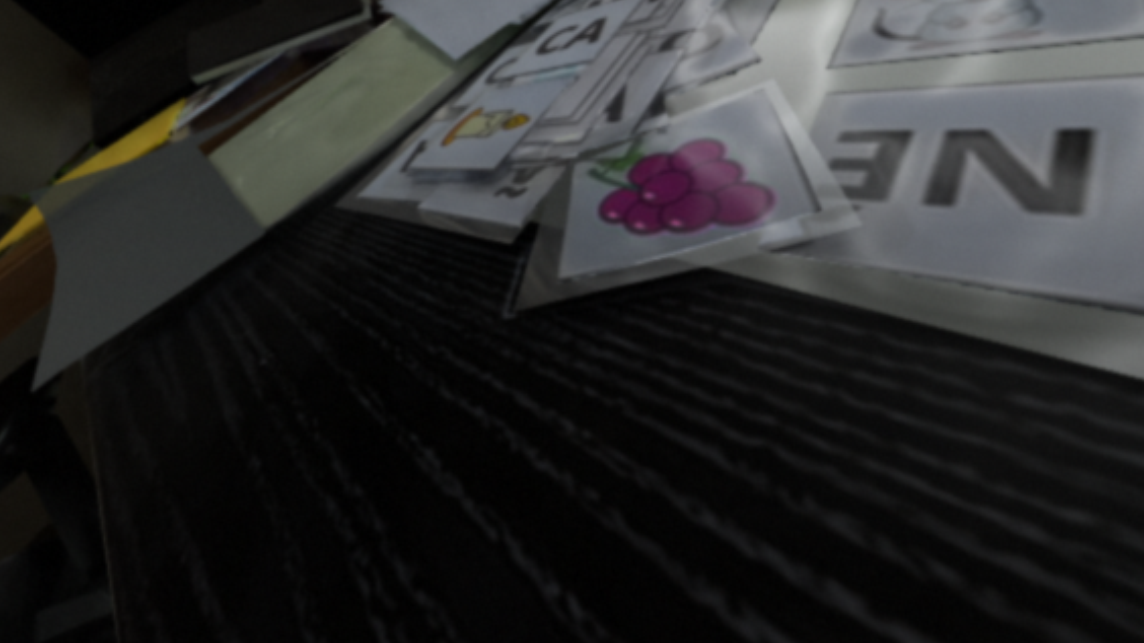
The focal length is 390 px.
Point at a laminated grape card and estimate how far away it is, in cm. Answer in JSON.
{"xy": [777, 183], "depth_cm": 7.5}
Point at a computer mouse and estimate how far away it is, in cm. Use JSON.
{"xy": [11, 207], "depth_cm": 50.0}
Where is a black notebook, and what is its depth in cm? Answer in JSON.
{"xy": [232, 43], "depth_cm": 53.9}
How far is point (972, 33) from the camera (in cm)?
8.3
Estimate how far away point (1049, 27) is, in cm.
7.6
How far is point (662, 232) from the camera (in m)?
0.079
